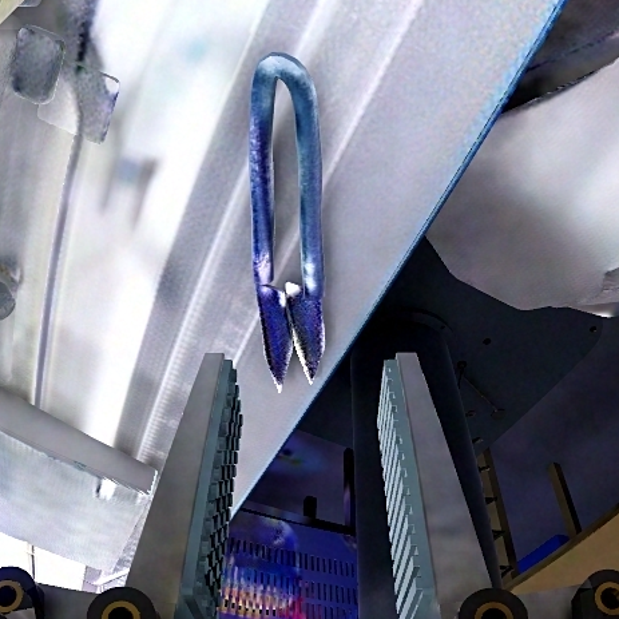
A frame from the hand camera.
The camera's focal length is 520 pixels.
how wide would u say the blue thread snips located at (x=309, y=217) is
2.2 cm
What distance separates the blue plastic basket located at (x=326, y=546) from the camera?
104.8 cm
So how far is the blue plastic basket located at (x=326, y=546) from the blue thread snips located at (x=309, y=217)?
104.8 cm
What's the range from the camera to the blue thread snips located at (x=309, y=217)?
16.2 cm
